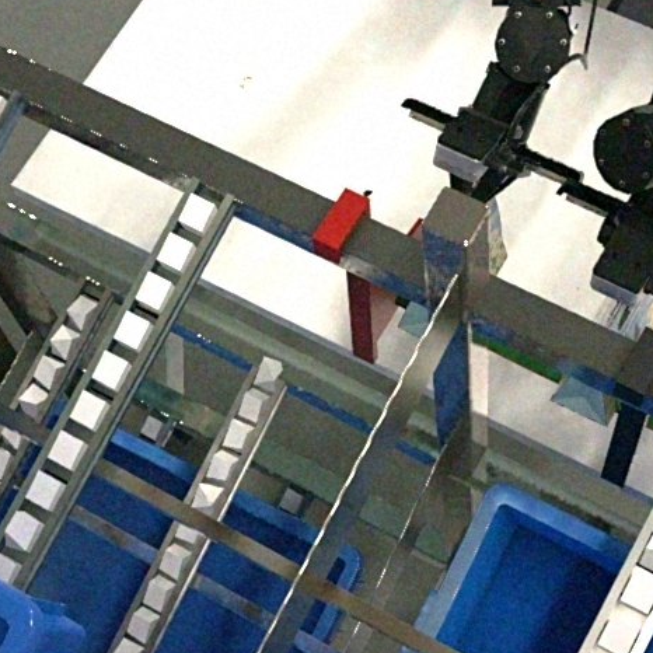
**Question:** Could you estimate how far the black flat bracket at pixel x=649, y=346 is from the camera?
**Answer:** around 4.0 ft

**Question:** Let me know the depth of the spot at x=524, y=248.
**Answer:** around 5.4 ft

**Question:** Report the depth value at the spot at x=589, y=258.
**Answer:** around 5.4 ft

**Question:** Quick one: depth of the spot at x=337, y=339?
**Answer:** around 5.3 ft

